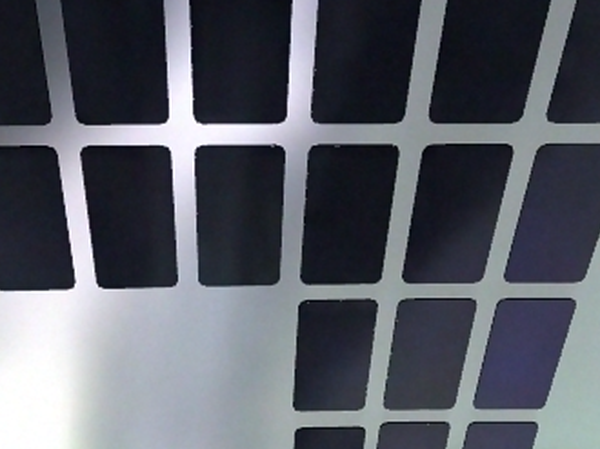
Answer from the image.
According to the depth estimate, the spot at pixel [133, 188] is 4.0 in from the camera.
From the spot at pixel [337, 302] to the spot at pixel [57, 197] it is 1.2 in.
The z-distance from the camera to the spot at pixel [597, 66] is 3.8 in.
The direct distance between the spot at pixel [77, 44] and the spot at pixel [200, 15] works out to 0.4 in.
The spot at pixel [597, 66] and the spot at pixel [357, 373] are 1.7 in apart.
